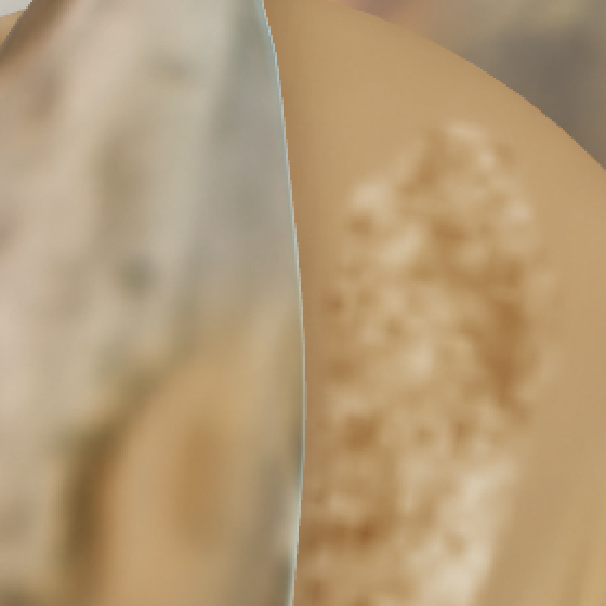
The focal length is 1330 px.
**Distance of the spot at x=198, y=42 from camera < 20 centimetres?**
yes

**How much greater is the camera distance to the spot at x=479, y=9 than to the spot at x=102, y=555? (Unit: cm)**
2.2 centimetres

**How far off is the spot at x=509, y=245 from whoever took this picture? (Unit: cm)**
13.1 centimetres

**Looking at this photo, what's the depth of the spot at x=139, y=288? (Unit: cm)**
11.5 centimetres

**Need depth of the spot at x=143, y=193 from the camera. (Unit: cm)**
11.7 centimetres

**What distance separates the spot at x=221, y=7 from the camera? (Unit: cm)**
12.5 centimetres

